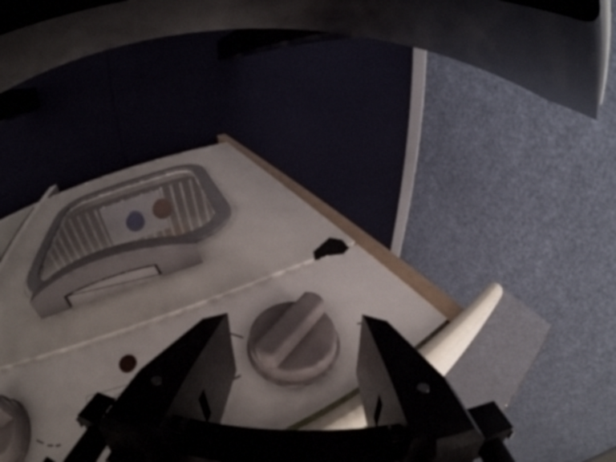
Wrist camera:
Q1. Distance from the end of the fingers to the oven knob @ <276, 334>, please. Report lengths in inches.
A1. 0.8 inches.

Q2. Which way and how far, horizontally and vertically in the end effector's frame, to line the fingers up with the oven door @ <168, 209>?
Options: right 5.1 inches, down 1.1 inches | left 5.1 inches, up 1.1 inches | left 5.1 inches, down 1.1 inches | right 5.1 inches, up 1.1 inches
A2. left 5.1 inches, up 1.1 inches

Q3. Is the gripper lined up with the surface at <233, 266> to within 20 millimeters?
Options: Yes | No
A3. No

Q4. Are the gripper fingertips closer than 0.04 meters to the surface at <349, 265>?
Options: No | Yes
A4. No

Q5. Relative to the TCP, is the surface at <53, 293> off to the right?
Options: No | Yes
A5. No

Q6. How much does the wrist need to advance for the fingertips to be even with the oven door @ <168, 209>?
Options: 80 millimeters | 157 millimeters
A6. 157 millimeters

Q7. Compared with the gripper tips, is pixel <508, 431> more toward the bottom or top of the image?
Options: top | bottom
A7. bottom

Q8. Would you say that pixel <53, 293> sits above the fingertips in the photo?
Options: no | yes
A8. yes

